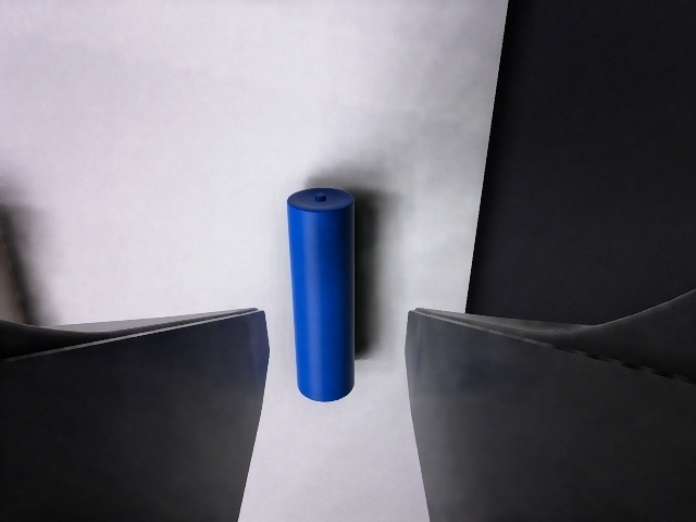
[INFO] true distance pixel 332,148 to pixel 257,274: 4 centimetres
[INFO] camera-to-pixel 79,179 distance: 12 centimetres
[INFO] pixel 230,128 distance from pixel 153,36: 2 centimetres
[INFO] pixel 332,148 depth from viewpoint: 12 centimetres
[INFO] pixel 257,274 z distance from camera: 13 centimetres
